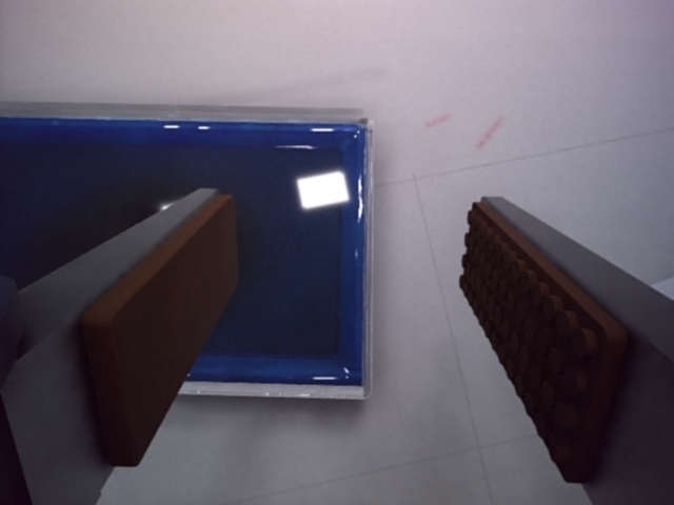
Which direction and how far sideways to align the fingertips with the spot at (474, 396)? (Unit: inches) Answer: right: 1.6 inches
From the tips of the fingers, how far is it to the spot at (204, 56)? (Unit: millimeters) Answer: ~117 millimeters
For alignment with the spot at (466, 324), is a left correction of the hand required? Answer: no
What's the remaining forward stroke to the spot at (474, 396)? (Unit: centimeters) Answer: ~2.5 centimeters
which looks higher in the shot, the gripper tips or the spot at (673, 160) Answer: the spot at (673, 160)
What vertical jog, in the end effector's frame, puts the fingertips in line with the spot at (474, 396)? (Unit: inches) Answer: down: 2.4 inches
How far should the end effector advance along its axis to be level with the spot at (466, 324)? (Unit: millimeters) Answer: ~38 millimeters
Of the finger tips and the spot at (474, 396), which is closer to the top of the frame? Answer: the finger tips
